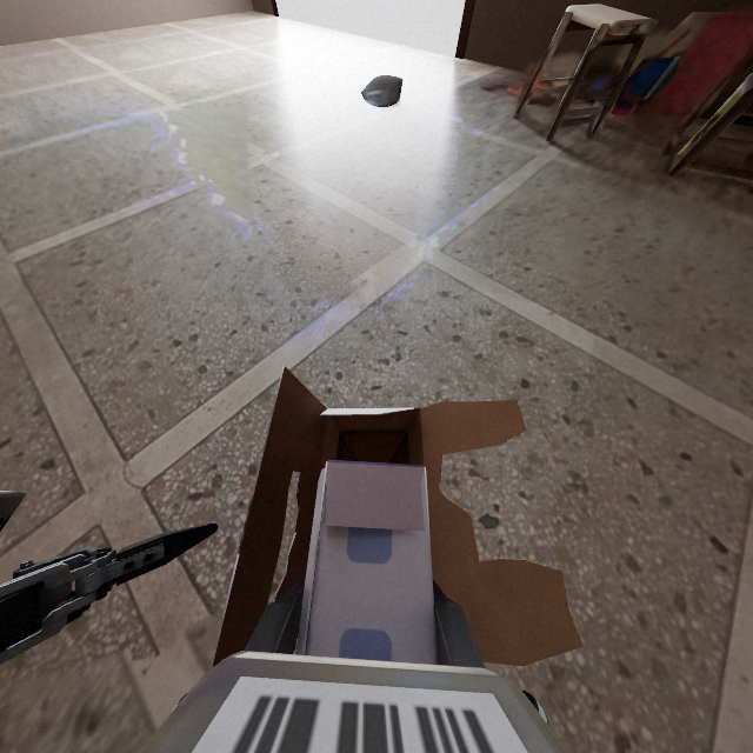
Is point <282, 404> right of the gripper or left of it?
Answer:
left
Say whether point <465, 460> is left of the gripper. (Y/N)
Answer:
N
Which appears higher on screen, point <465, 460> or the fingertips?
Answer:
point <465, 460>
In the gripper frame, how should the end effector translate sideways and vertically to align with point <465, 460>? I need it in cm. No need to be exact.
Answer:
20 cm to the right; 4 cm down
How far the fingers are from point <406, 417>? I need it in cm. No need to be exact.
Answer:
approx. 30 cm
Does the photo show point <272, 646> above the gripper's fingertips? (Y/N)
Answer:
N
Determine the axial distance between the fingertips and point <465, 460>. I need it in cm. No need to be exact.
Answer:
approx. 36 cm
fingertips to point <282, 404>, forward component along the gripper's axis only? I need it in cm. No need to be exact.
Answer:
approx. 9 cm
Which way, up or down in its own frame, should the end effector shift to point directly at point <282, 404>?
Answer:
up
